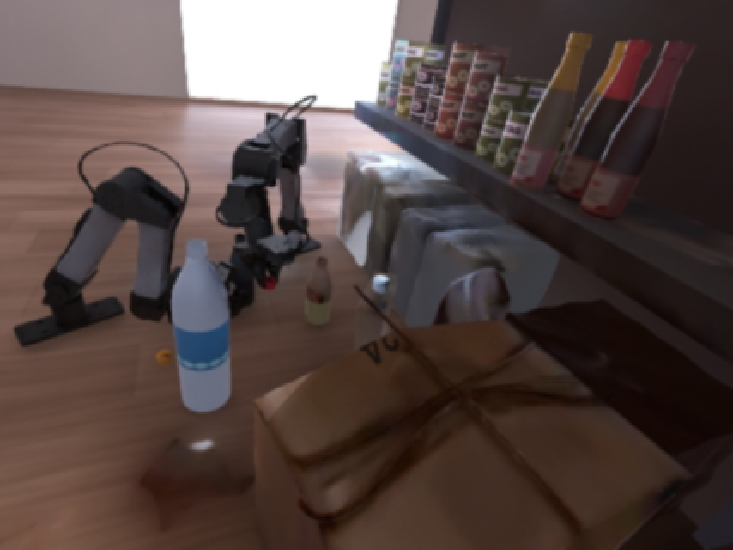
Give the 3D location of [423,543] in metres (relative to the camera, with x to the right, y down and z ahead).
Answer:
(0.047, 0.224, 0.327)

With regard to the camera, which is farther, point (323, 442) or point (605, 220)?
point (605, 220)

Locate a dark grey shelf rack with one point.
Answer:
(697, 262)

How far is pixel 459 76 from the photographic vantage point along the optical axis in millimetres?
854

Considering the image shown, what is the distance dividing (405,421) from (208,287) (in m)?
0.373

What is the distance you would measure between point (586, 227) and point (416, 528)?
1.442 ft

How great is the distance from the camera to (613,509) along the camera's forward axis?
366 millimetres

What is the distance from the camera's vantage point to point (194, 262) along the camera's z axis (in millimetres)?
590

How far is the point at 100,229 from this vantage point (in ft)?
2.392

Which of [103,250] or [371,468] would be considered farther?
[103,250]

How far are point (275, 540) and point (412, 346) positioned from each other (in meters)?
0.300

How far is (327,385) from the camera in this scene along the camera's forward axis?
0.456 metres

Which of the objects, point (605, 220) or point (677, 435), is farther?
point (605, 220)

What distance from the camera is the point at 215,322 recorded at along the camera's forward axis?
2.080ft

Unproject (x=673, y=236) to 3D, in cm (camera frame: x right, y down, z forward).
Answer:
(43.6, -5.5, 56.9)

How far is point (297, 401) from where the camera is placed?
43.7 centimetres

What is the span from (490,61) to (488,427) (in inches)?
27.02

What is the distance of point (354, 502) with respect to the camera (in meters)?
0.346

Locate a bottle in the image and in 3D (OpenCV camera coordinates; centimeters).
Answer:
(318, 296), at (-11.7, 5.2, 93.6)
